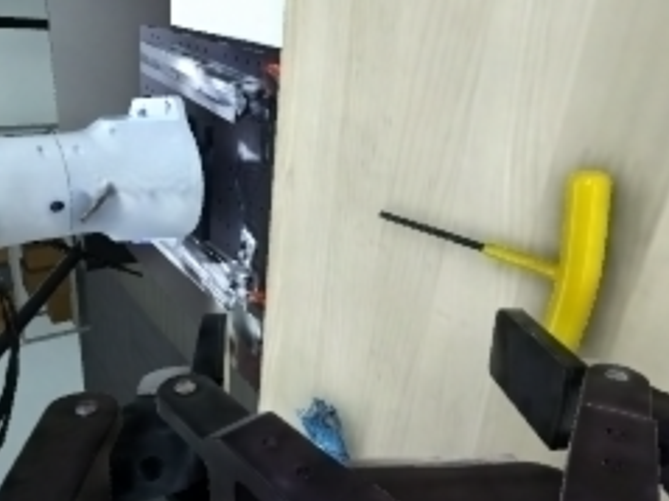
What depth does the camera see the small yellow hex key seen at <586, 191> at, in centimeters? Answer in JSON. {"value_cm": 20.7}
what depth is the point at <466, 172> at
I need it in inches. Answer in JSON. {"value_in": 10.2}
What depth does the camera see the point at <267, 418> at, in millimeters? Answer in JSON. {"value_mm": 94}
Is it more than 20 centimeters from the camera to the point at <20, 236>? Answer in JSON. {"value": true}
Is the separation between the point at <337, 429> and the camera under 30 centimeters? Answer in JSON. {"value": false}
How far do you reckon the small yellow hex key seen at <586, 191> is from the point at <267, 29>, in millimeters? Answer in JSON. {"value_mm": 452}
